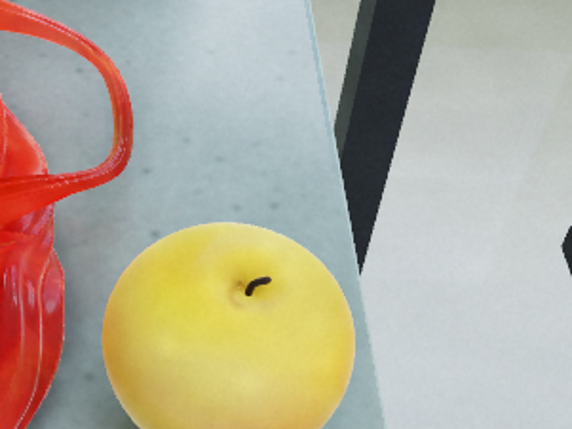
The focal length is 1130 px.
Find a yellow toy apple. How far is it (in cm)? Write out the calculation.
Location: (217, 388)
Opposite edges: (142, 428), (315, 256)
Size in the image = √((315 - 142)² + (428 - 256)²) = 244 px
Physical size ≈ 7.6 cm
Distance from the camera = focal length · physical size / size in the image = 1130 · 7.6 / 244 = 35.2 cm
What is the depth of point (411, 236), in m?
1.465
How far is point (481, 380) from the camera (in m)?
1.320
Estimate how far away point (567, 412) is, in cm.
129.3
